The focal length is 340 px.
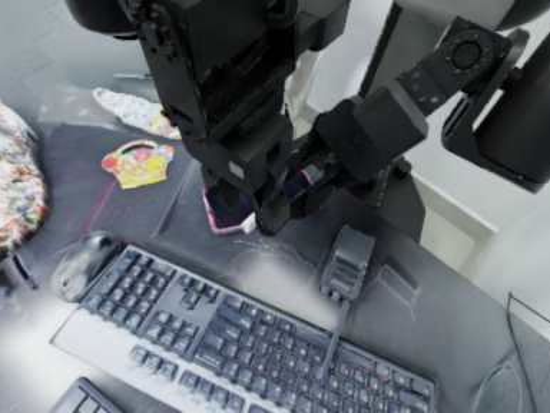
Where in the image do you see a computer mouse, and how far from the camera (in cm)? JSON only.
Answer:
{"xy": [85, 253], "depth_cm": 45.8}

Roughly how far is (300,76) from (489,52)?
906 millimetres

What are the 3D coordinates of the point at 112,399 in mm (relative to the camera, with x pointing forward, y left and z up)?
(411, 200, -237)

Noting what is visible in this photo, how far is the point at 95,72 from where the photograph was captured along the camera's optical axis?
658 mm

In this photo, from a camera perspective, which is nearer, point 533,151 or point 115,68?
point 533,151

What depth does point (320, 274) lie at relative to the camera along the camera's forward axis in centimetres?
50.3

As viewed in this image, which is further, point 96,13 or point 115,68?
point 115,68

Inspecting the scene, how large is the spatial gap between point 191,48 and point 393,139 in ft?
0.458

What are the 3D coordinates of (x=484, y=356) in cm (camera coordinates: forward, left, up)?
(46.7, -29.1, -20.8)

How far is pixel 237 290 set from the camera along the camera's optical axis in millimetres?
473

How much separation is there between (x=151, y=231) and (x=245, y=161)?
0.330 meters

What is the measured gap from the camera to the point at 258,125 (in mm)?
256

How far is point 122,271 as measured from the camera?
1.494 ft

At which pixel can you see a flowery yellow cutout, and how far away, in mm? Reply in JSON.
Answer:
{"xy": [123, 168], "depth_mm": 558}

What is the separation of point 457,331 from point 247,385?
1.005ft

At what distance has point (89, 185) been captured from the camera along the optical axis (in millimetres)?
543

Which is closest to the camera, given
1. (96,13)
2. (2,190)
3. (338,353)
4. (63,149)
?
(96,13)

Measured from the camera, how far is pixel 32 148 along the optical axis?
0.553m

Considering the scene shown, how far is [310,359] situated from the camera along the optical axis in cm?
42.2
